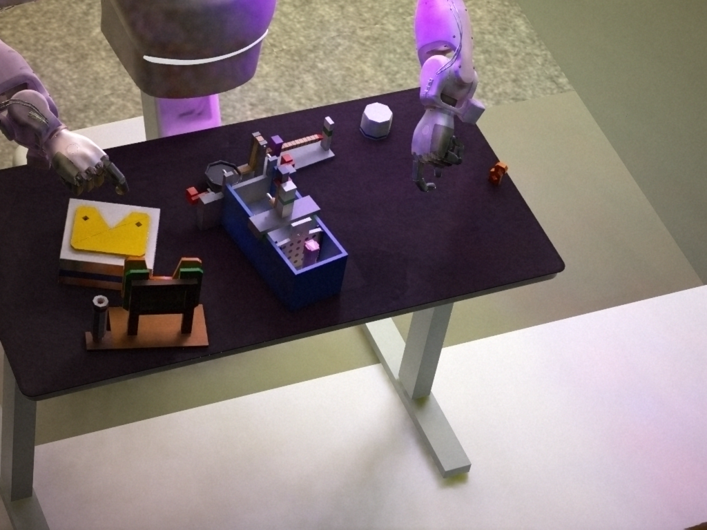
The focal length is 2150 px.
**Question:** Estimate, in the real 3D scene, the distance from the yellow plate at (96,238) to the surface at (485,422). (Unit: meters) No need to be exact. Tell me briefly.
**Answer:** Best guess: 1.3 m.

**Question:** How much distance separates the camera from the plate rack at (168,326)? (Unit: meters) No need to be exact. Tell me briefly.
**Answer:** 4.3 m.

**Question:** Who's closer to the camera, the surface at (607,176) or the yellow plate at (96,238)? Answer in a sentence.
**Answer:** It looks like the yellow plate at (96,238) is nearer.

**Question:** Say the depth of the surface at (653,297). (Unit: meters) No need to be exact. Tell me briefly.
**Answer:** 5.6 m from the camera.

**Question:** What's the depth of the white box at (92,276) in this frame? (Unit: meters) No need to be exact. Tell me briefly.
**Answer:** Close to 4.3 m.

**Question:** Camera-wise, the surface at (326,215) or the surface at (97,63), which is closer? Answer in a sentence.
**Answer:** The closer one is the surface at (326,215).

**Question:** Which lies at a shorter distance from the camera: the surface at (543,487) or the grey slab at (267,222)? Answer in a sentence.
**Answer:** The grey slab at (267,222) is closer.

